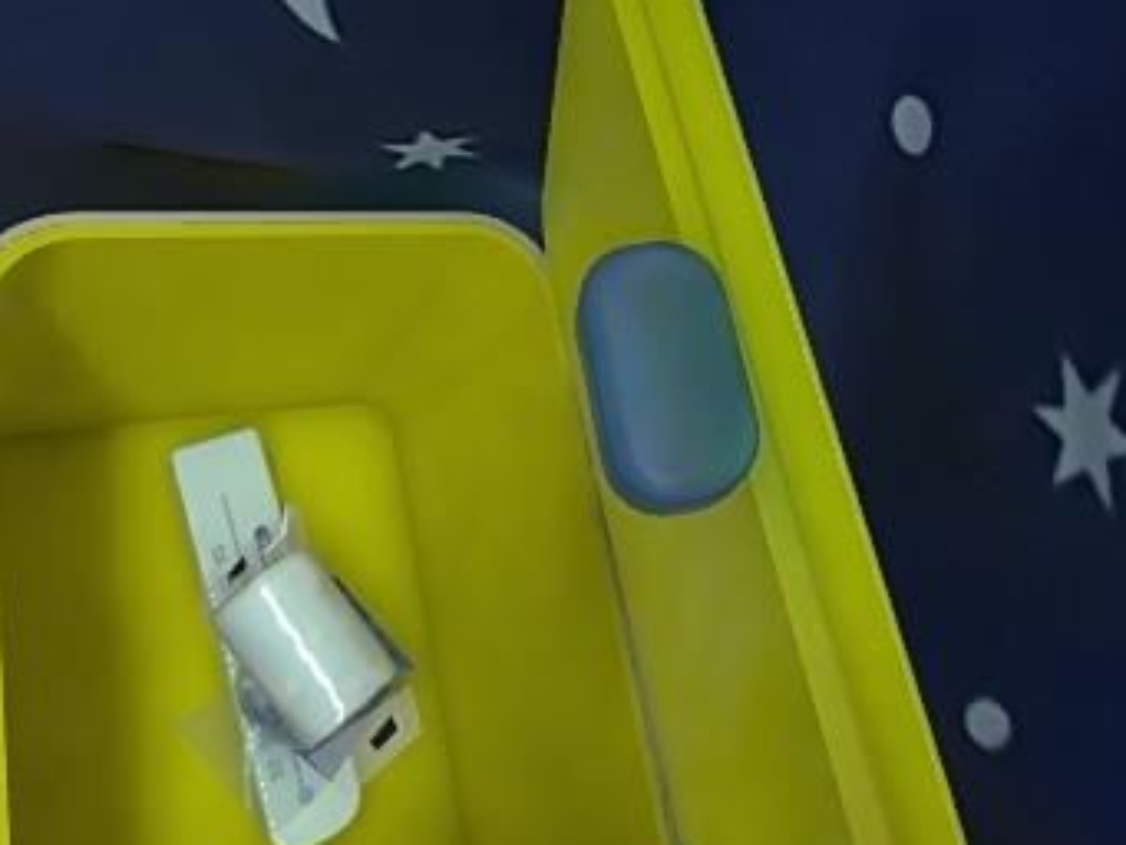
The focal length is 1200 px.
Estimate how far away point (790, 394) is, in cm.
21.6
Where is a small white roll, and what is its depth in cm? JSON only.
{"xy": [295, 651], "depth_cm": 37.0}
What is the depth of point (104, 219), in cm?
31.8
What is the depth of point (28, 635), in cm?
37.9
